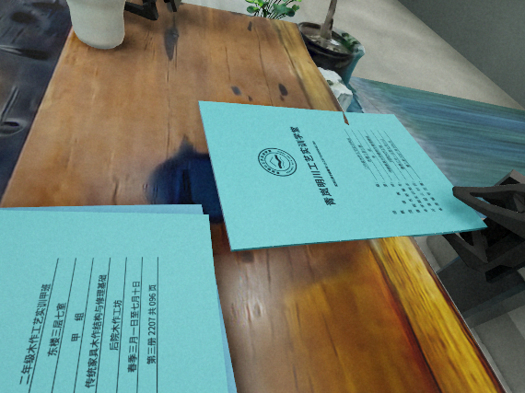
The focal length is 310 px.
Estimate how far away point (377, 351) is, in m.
0.23
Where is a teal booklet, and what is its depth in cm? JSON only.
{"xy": [317, 161], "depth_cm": 35.7}
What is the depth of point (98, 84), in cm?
36.2
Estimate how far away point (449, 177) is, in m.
1.75
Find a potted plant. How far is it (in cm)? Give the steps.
Position in the image: (285, 9)
Edge pixels: (247, 9), (298, 9)
Span in the image = 298 − 247 = 51 px
True span ≈ 22.6 cm
Depth = focal length × true span / span in the image = 310 × 22.6 / 51 = 137.4 cm
